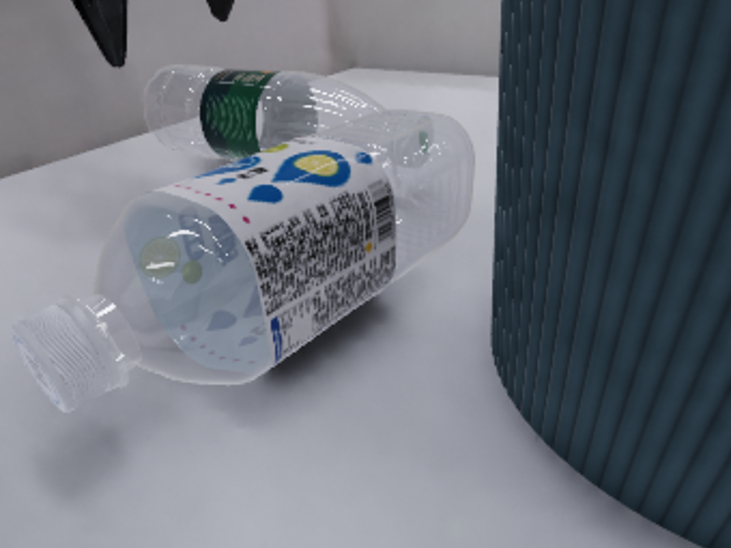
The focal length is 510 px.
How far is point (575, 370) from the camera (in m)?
0.130
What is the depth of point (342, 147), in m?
0.194
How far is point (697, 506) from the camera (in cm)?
12.1
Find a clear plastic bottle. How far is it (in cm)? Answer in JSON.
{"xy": [173, 286], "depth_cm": 14.7}
